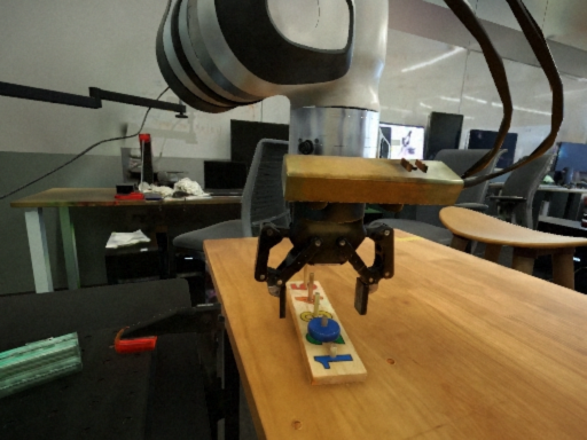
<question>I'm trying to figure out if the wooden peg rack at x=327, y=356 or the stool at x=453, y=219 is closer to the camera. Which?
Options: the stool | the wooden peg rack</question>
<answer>the wooden peg rack</answer>
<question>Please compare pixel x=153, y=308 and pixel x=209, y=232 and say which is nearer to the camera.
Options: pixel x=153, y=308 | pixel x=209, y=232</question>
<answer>pixel x=153, y=308</answer>
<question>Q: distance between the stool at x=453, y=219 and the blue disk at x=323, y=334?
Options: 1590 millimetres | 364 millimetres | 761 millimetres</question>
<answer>761 millimetres</answer>
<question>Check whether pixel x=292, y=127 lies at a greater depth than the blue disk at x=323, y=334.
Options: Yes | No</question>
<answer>No</answer>
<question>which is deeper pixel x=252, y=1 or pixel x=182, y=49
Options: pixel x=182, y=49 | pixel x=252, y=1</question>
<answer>pixel x=182, y=49</answer>
